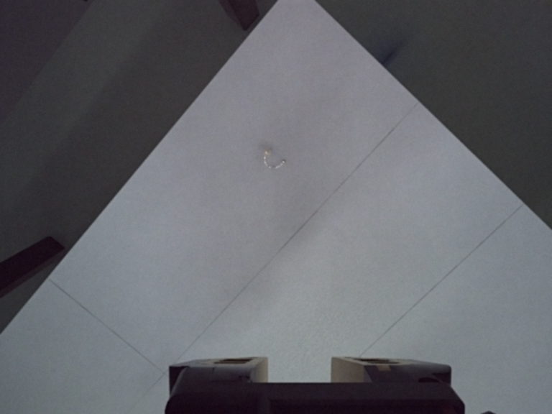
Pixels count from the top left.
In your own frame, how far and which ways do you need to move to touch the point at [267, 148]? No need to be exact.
1 inch left, then 4 inches up, then 4 inches forward
